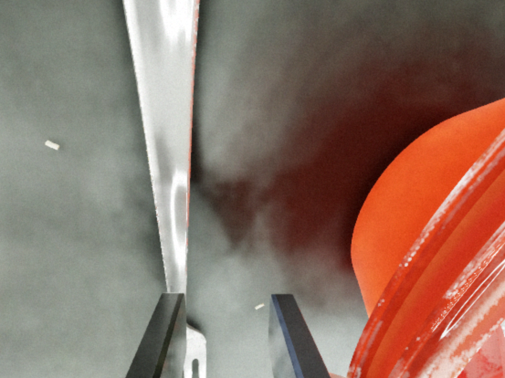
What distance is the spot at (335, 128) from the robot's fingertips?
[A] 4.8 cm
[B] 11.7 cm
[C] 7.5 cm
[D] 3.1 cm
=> C
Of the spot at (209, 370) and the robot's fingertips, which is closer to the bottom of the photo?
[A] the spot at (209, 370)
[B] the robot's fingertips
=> A
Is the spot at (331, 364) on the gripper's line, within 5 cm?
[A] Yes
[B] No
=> B
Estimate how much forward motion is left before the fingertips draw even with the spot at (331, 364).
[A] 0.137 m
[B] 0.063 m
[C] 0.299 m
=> B
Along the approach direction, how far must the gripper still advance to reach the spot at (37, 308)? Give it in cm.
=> 0.5 cm.
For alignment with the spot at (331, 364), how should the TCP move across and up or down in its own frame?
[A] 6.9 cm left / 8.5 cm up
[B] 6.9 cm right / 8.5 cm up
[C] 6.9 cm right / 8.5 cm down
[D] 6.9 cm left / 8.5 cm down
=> C
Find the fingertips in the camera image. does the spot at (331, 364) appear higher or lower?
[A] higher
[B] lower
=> B
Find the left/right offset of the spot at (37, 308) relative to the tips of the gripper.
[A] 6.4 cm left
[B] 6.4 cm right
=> A
